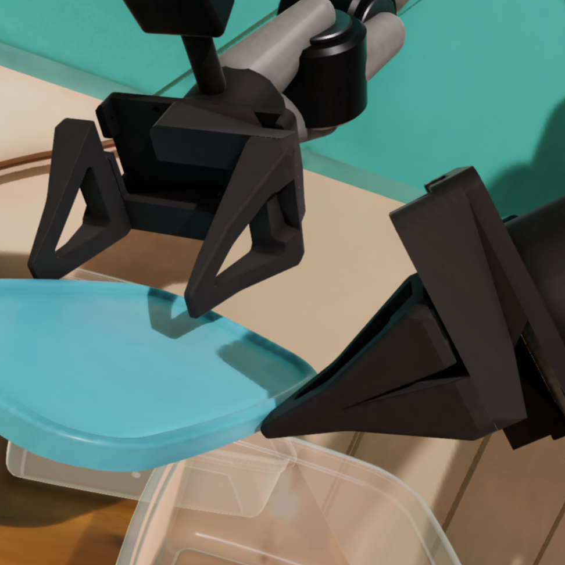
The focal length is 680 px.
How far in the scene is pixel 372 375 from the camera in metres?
0.211

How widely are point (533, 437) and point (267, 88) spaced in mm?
216

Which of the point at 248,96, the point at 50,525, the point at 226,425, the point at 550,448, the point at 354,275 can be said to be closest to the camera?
the point at 226,425

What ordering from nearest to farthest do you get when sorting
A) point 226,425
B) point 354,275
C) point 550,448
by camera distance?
1. point 226,425
2. point 354,275
3. point 550,448

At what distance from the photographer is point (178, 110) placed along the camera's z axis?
0.321 meters

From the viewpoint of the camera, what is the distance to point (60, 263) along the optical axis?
1.016ft

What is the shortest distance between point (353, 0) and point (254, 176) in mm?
182

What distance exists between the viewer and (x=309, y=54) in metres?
0.370

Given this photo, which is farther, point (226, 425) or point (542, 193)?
point (542, 193)

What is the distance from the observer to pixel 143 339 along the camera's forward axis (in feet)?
0.925

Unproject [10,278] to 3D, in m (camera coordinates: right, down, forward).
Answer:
(-0.239, -0.004, 0.600)

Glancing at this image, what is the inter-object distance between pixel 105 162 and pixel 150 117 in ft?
0.105

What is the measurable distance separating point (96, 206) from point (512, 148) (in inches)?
19.43

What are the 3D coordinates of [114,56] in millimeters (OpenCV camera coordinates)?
(-146, -197, 592)

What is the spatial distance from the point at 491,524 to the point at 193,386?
2.103ft

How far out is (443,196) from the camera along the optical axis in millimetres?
193

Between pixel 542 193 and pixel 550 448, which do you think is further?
pixel 550 448

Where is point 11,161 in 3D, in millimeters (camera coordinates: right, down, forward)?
(-220, -98, 553)

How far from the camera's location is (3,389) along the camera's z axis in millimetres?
191

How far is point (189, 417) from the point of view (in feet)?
0.733

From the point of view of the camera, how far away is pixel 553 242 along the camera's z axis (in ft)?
0.660

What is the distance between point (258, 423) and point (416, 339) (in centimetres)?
7.4

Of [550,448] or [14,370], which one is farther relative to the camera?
[550,448]
